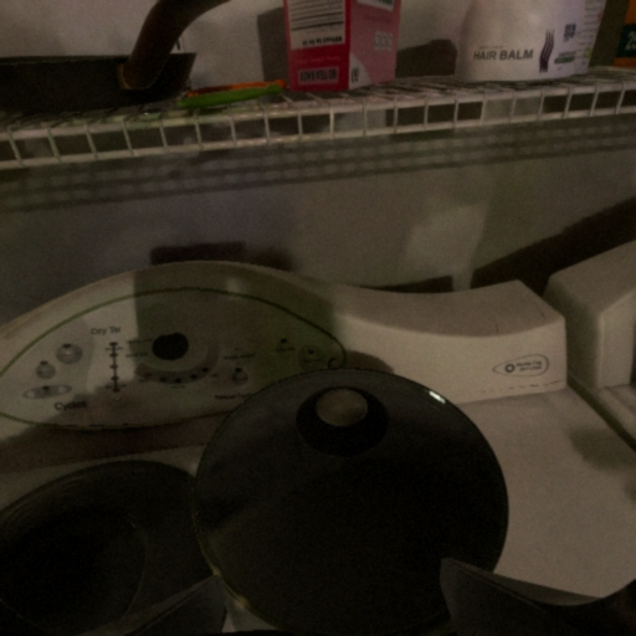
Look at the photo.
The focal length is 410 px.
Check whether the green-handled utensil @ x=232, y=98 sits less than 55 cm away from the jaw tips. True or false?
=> True.
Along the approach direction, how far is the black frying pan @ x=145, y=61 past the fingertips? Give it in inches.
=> That'd be 9 in.
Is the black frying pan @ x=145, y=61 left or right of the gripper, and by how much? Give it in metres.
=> For the black frying pan @ x=145, y=61: 0.11 m to the left.
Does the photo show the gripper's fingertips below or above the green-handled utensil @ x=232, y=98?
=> The gripper's fingertips appear below the green-handled utensil @ x=232, y=98 in the photo.
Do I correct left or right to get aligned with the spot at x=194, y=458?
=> Confirmed: left.
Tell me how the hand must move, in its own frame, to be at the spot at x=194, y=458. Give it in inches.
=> In the gripper's frame, the offset from the fingertips to the spot at x=194, y=458 is 5 in to the left, 6 in down and 10 in forward.
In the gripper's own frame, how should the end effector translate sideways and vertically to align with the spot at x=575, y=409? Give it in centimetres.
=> To line the gripper up with the spot at x=575, y=409 in its own frame, it should move 29 cm to the right and 11 cm down.
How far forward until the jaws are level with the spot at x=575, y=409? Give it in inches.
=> 11 in in the pointing direction.
